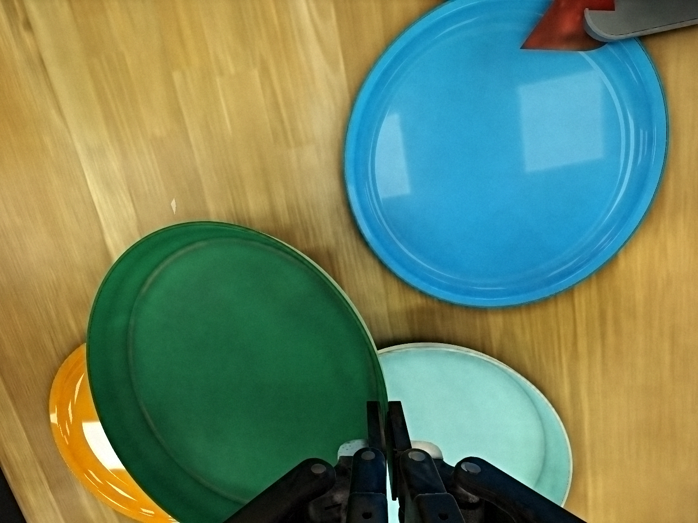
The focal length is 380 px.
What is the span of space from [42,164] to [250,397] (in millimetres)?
214

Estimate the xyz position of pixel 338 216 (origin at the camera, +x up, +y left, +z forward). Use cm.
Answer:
(3.0, 0.7, 24.7)

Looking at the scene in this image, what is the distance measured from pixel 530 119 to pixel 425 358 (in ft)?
0.534

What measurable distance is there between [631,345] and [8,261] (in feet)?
1.447

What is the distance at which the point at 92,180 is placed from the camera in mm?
260

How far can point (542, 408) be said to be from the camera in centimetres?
25.4

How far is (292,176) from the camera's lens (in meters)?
0.244

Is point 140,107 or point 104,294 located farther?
point 140,107

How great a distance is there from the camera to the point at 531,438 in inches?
10.58

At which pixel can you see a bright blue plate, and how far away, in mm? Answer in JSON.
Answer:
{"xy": [493, 181], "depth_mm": 228}

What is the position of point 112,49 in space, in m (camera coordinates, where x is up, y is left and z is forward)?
(0.132, 0.147, 0.237)

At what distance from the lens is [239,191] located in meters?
0.250

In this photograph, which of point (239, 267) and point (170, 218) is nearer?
point (239, 267)

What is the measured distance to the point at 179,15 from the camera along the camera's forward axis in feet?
0.746

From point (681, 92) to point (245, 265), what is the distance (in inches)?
10.11

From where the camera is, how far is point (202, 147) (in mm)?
246

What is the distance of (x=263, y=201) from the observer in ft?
0.820

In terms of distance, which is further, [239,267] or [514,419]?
[514,419]
